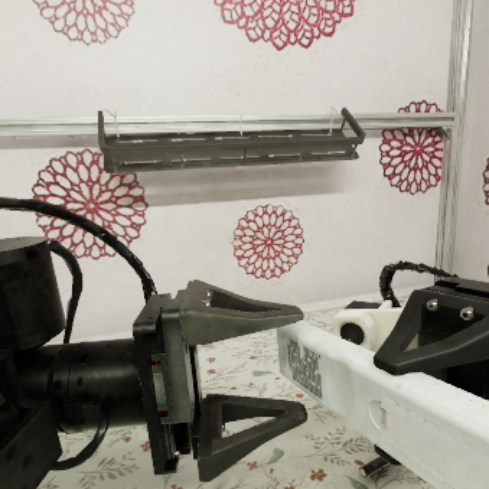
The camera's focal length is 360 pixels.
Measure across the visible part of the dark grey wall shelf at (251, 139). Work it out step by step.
True span ~ 48.9 cm
Edges: (98, 142), (364, 137)
Span in pixels = sqrt((364 - 98)**2 + (142 - 137)**2) = 266 px
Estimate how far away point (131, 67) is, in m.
0.659
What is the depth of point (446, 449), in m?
0.157
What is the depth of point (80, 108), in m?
0.654
